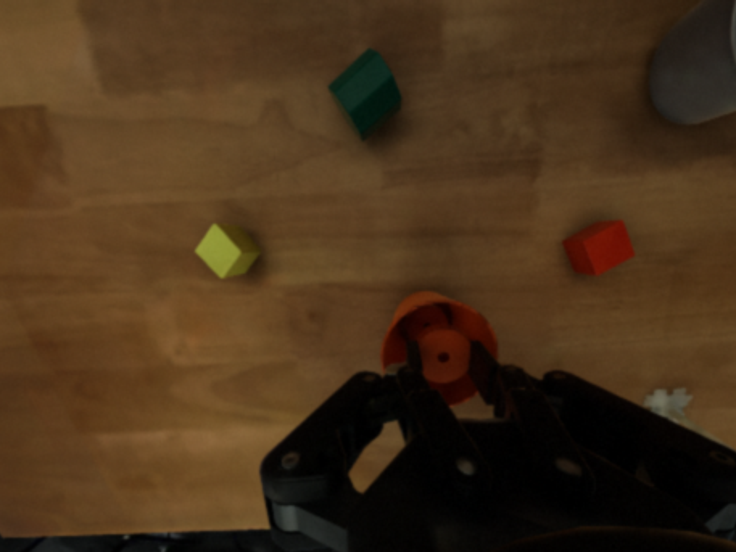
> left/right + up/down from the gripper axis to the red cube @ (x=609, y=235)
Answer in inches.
The gripper should go 5.5 in right and 2.9 in up.
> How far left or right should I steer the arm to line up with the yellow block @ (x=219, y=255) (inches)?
About 6.5 in left.
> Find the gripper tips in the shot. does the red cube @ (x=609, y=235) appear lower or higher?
The red cube @ (x=609, y=235) is higher in the shot.
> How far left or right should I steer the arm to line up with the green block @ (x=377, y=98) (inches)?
About 1.6 in left.
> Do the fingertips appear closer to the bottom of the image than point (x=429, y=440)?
No.
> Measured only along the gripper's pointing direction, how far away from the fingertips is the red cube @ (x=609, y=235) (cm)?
Around 6.0 cm forward.
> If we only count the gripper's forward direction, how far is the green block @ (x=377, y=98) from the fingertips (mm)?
It's 57 mm.
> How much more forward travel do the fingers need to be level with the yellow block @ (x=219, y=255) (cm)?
5.4 cm forward.
